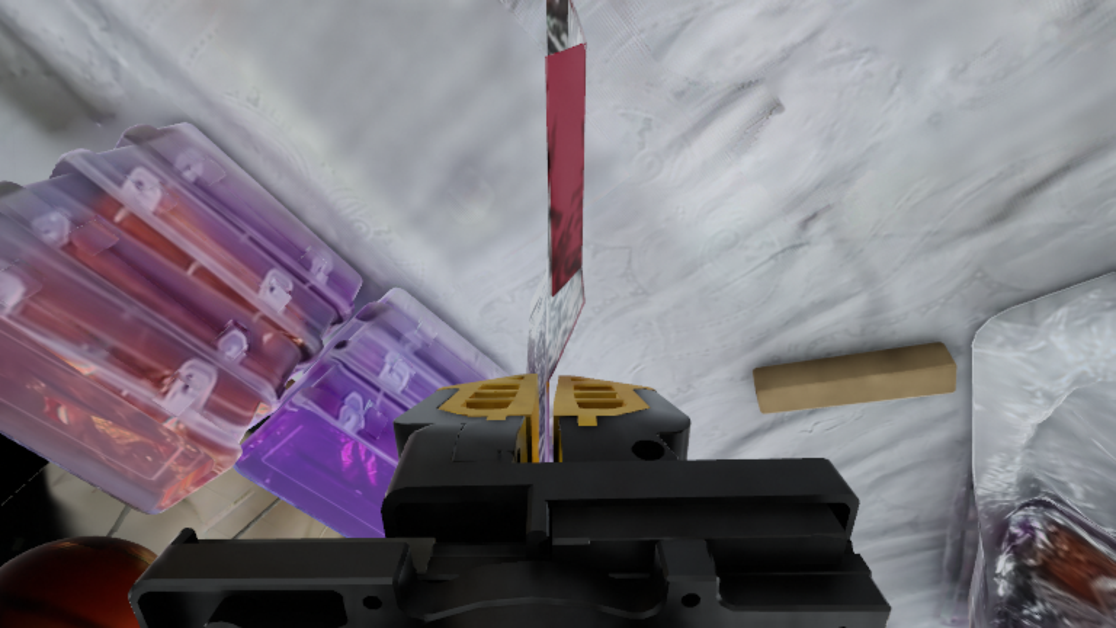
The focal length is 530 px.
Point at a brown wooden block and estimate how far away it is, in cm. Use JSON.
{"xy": [922, 361], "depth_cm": 33.5}
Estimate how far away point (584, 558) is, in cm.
7.3
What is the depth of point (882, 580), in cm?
51.4
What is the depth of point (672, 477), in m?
0.081
